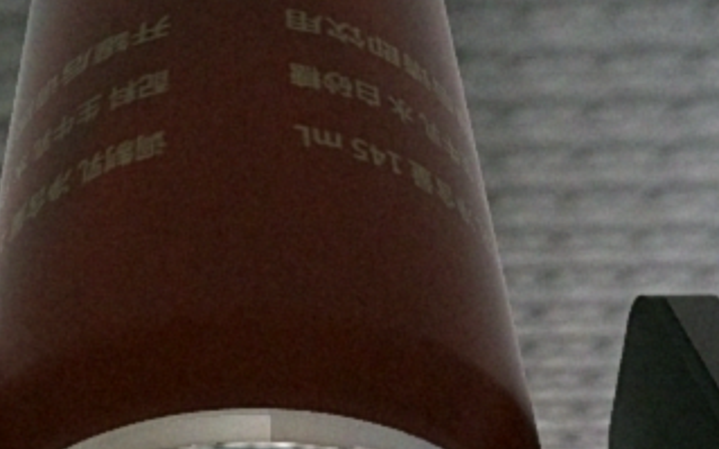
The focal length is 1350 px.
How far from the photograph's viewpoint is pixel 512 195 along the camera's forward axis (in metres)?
0.20

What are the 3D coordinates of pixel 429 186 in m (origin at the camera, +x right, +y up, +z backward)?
(0.006, 0.003, -0.122)

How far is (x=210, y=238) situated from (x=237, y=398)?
0.01 m

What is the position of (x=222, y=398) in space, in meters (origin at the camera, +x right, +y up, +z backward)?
(-0.010, -0.013, -0.098)

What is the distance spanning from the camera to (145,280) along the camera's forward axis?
0.10 metres

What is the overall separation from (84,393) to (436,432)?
27 millimetres

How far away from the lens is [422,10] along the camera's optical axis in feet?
0.49

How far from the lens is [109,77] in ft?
0.42

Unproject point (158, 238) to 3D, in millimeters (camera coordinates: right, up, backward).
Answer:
(-16, -1, -108)

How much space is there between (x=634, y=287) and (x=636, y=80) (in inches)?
1.59

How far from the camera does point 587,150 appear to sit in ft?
0.64

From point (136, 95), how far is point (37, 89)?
19 mm

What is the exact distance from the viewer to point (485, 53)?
0.599ft

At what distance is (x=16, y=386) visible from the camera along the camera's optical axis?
0.10 metres

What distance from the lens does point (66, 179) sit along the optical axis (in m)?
0.12

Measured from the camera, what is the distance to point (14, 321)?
110 millimetres
